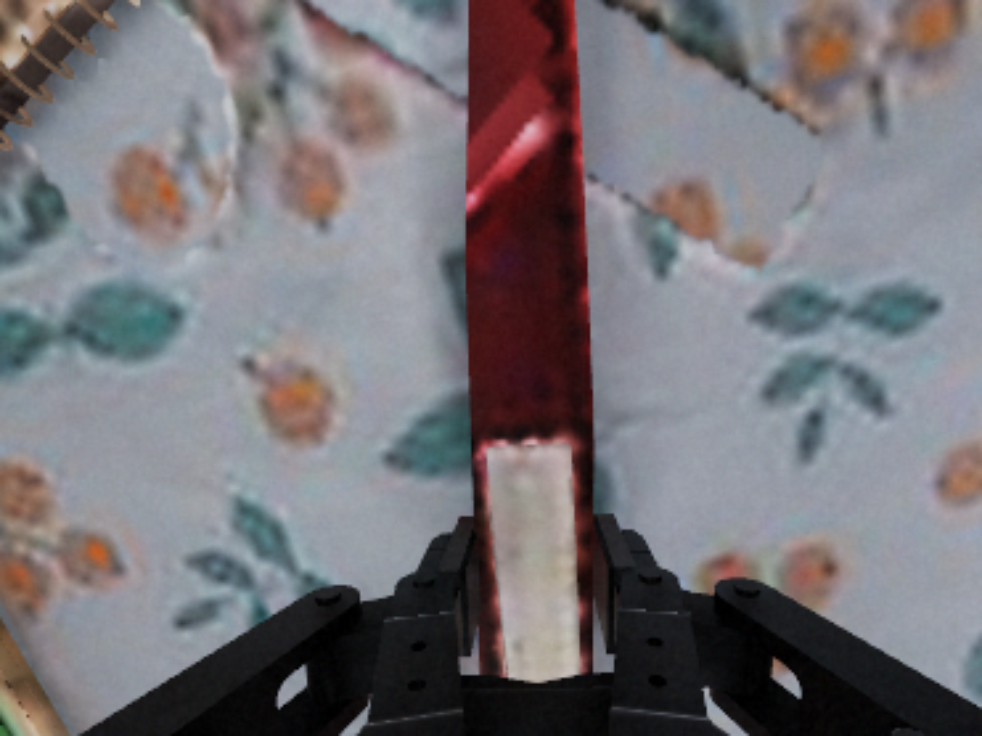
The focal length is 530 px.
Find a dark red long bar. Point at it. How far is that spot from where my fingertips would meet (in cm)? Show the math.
Where the fingertips would meet: at (537, 557), depth ≈ 15.1 cm
Dark red long bar: at (533, 620), depth ≈ 14.3 cm
Forward = object depth − fingertip depth = 14.3 − 15.1 = -0.8 cm
Right of the fingertips ≈ -0.1 cm
Down from the fingertips ≈ 1.6 cm
Distance = √(forward² + right² + down²) = √((-0.8)² + (-0.1)² + 1.6²) = 1.8 cm
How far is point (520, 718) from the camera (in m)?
0.074
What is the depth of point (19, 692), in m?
0.178
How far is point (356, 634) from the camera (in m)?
0.102
